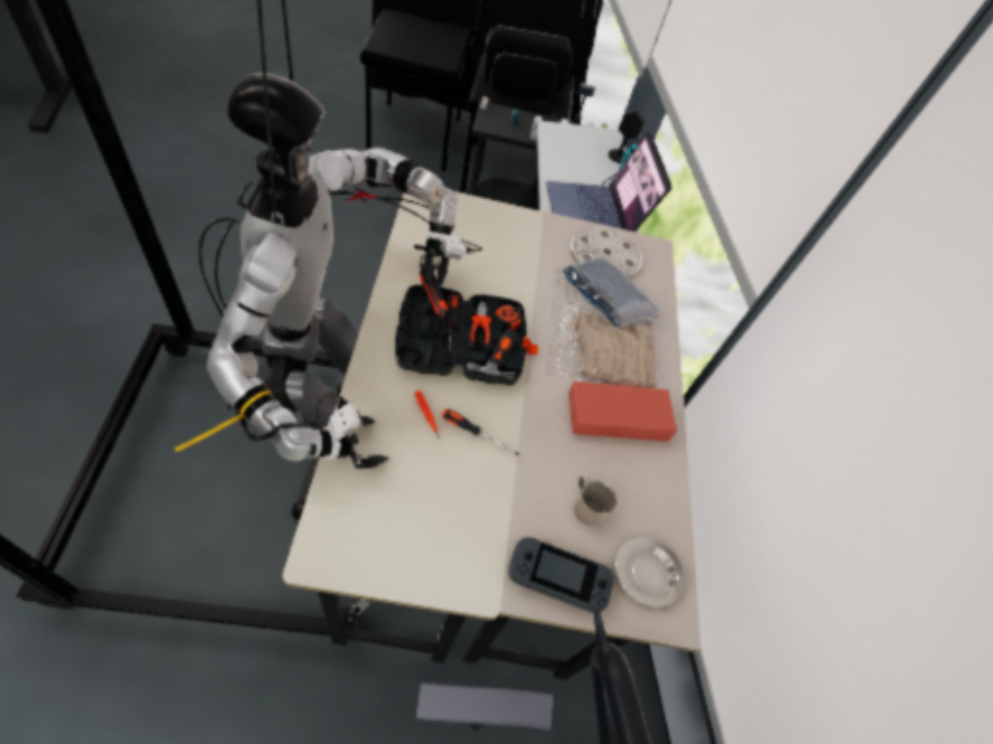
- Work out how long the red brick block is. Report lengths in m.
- Roughly 0.23 m.
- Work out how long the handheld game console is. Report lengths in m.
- Roughly 0.19 m.
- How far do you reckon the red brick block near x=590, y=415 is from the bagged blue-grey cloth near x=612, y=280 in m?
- Roughly 0.45 m.
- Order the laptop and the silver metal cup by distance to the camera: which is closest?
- The silver metal cup.
